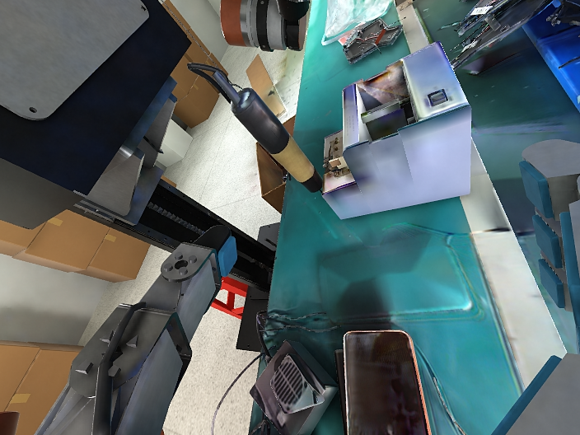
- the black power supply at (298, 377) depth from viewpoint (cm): 27
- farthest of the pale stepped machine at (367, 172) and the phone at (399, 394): pale stepped machine
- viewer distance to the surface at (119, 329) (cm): 8
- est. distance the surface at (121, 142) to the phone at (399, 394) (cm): 38
